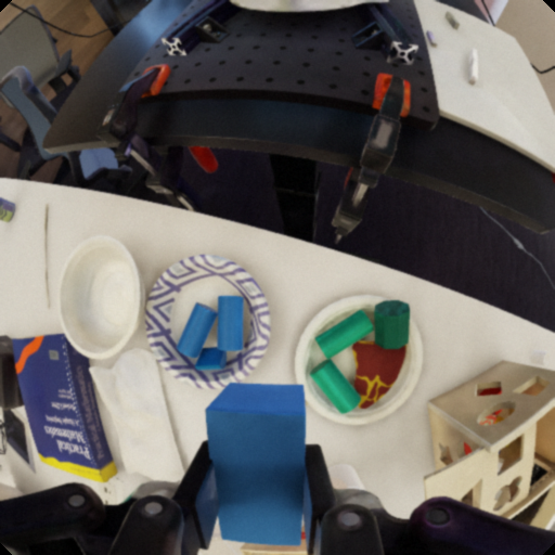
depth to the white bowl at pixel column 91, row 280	31.9cm
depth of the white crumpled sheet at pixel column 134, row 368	30.9cm
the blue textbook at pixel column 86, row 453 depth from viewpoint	26.0cm
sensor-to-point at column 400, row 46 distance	14.8cm
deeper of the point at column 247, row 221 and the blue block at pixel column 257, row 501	the point at column 247, row 221
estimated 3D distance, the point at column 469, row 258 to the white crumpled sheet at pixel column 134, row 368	130.0cm
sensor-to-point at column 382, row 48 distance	16.2cm
